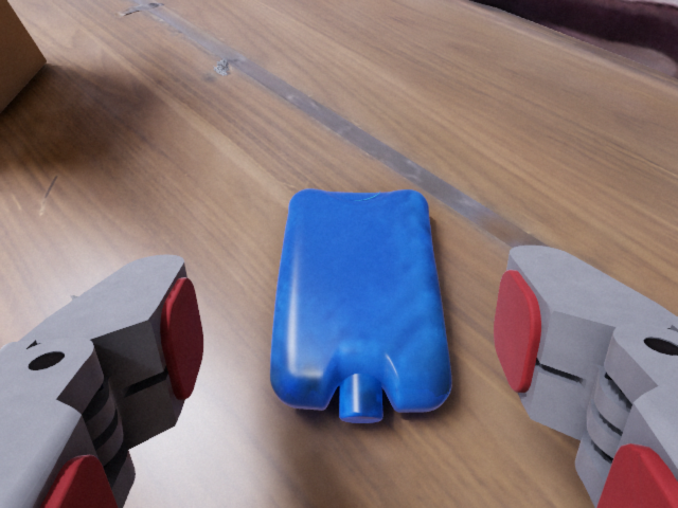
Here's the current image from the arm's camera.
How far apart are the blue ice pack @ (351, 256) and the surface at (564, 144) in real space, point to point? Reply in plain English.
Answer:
approx 8.4 inches
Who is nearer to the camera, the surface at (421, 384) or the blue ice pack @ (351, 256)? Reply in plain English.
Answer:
Should be the surface at (421, 384).
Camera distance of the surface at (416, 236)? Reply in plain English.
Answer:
The depth is 8.4 inches.
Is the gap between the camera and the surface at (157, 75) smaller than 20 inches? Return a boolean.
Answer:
true
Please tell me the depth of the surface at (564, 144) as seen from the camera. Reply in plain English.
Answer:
The depth is 11.7 inches.
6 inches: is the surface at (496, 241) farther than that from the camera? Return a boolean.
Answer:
true
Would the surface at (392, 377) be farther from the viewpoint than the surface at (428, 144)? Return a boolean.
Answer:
false
